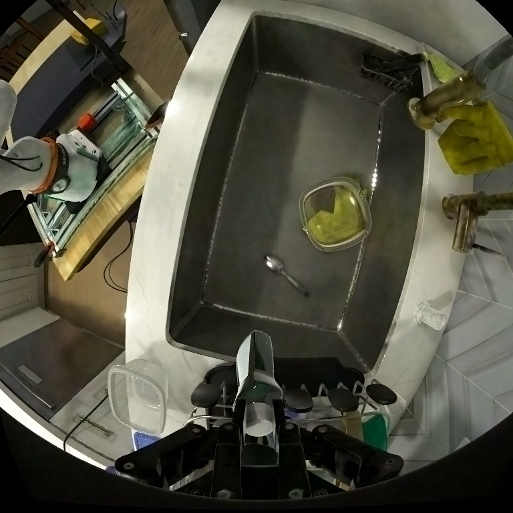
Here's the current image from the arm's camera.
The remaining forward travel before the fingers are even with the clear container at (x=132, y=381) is 24.7 centimeters.
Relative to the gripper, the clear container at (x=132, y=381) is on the left.
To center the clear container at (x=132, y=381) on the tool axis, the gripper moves 25.5 centimeters left and 10.8 centimeters down.
